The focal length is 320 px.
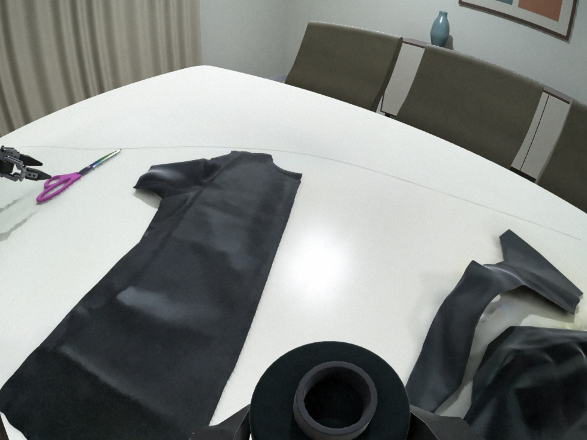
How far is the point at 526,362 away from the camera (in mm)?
257

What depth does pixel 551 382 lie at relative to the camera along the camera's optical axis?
0.234 meters

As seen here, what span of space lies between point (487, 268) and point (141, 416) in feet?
1.452

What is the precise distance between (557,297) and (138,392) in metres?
0.582

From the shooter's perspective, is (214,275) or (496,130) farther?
(496,130)

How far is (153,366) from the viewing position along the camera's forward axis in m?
0.295

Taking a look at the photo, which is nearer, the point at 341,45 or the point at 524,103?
the point at 524,103

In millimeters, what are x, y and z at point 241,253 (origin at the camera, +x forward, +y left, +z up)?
(434, 73, -46)

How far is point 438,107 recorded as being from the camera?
3.289 feet

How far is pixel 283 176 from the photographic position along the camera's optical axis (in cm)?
58.7

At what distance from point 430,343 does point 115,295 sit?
39.7 centimetres

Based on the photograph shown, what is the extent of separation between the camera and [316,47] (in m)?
1.259

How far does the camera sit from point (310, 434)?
0.237ft

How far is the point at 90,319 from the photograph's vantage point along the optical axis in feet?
1.075

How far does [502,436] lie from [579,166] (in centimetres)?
97.8

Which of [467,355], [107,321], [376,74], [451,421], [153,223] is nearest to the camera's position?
[451,421]

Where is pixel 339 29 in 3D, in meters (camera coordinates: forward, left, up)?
(1.177, -0.197, 0.819)
